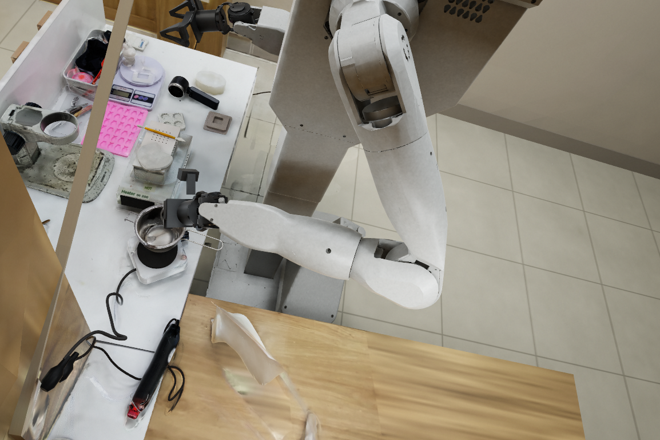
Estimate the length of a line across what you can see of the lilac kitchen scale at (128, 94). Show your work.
True size ≈ 15.5 cm
Opposite edges: (115, 75), (162, 87)
Apparent size = √((162 − 115)² + (87 − 75)²) = 49 px
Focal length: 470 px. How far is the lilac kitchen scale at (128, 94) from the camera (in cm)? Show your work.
Depth = focal length × true size ÷ apparent size = 470 × 15.5 ÷ 49 = 148.7 cm
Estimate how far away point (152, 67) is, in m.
1.624
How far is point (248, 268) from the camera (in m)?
1.842
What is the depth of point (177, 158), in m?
1.393
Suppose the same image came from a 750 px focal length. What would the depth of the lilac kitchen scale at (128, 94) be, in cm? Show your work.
Depth = focal length × true size ÷ apparent size = 750 × 15.5 ÷ 49 = 237.2 cm
